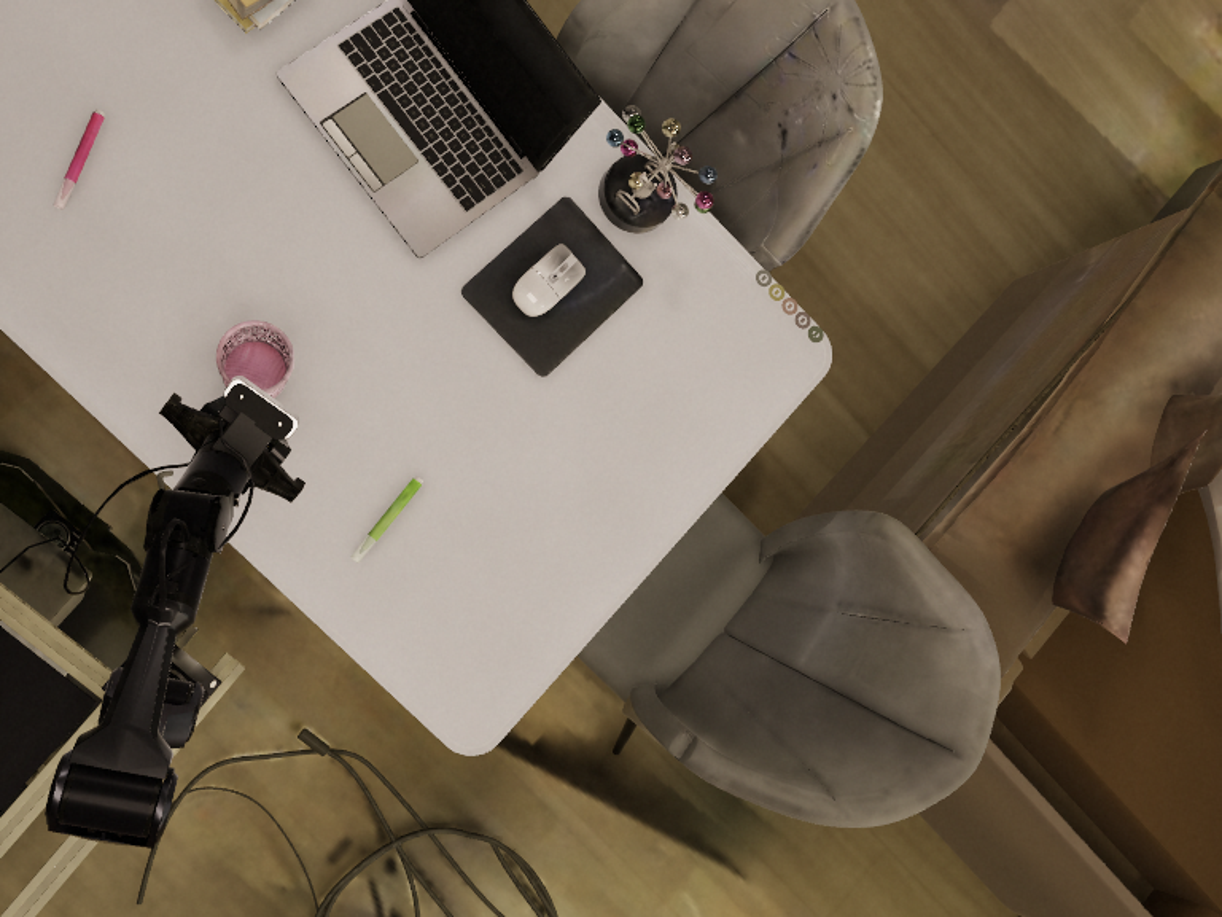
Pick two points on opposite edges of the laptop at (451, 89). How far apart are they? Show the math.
Real size ≈ 31.3 cm
Edge pixels: (346, 168), (542, 22)
Size in the image = √((542 − 346)² + (168 − 22)²) = 244 px
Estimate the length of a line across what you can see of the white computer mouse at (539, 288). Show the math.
Real size ≈ 10.5 cm
Edge pixels: (520, 308), (574, 254)
Size in the image = √((574 − 520)² + (308 − 254)²) = 76 px
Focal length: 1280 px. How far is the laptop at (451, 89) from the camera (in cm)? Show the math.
Distance from the camera = focal length × real size / size in the image = 1280 × 31.3 / 244 = 164.2 cm
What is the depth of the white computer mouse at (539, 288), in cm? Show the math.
Distance from the camera = focal length × real size / size in the image = 1280 × 10.5 / 76 = 176.8 cm
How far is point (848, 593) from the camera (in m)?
1.876
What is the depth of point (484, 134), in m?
1.678
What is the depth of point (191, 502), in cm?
118.4
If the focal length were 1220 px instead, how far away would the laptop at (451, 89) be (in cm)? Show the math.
Distance from the camera = focal length × real size / size in the image = 1220 × 31.3 / 244 = 156.5 cm
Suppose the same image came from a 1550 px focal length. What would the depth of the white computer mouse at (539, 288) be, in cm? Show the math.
Distance from the camera = focal length × real size / size in the image = 1550 × 10.5 / 76 = 214.1 cm
